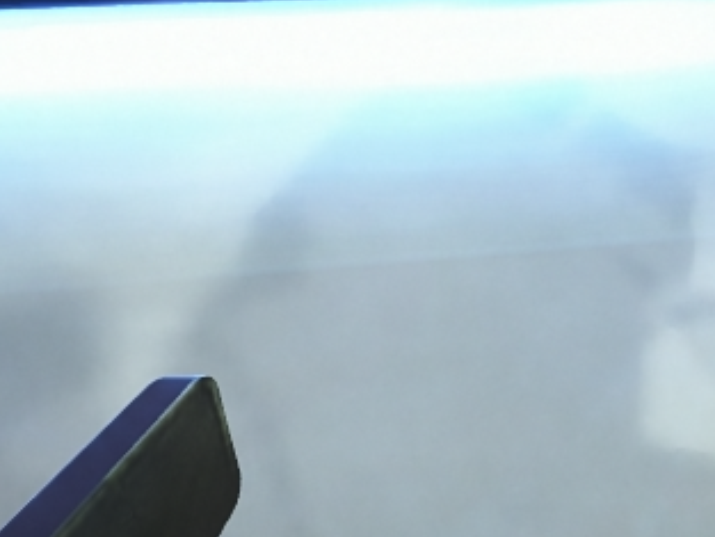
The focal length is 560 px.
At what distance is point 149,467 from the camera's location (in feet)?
0.247

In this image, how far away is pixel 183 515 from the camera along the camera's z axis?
0.081m

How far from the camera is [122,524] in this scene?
0.071 meters

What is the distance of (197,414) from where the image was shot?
0.273 ft
